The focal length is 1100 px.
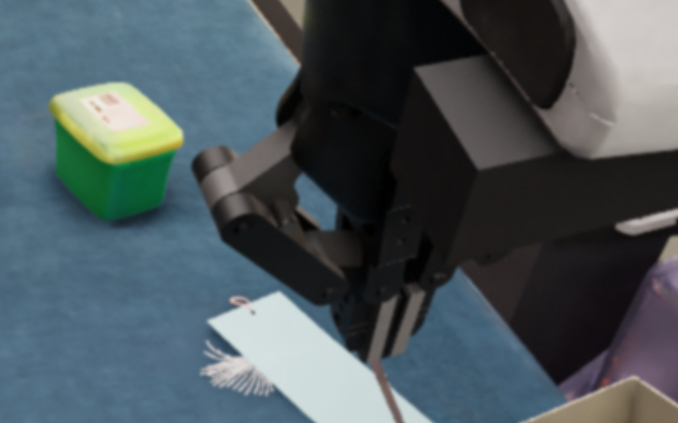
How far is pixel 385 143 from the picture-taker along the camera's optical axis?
274mm

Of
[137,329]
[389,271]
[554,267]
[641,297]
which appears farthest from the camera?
[554,267]

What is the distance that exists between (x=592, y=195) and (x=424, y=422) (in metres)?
0.542

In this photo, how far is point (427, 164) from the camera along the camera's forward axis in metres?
0.195

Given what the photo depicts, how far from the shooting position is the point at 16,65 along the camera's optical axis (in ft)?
3.199

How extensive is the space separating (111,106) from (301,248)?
560mm

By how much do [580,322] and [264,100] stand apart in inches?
14.19

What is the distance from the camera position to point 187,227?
83.8 centimetres

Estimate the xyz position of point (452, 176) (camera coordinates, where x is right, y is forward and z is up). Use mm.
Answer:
(19, 187, 6)

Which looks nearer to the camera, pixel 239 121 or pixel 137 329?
pixel 137 329

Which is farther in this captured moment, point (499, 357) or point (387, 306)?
point (499, 357)

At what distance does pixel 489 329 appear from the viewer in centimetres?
81.6

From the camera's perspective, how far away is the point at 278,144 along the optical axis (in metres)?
0.276

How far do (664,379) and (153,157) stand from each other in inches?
17.48

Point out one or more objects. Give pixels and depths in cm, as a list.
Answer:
- green box (93, 130): 79.1 cm
- pale rectangular tag (280, 343): 74.9 cm

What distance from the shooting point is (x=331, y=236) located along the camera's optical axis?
1.059 feet

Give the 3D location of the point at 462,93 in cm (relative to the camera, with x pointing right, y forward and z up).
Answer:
(2.1, 18.9, 2.0)

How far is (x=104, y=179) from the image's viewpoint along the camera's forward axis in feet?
2.614
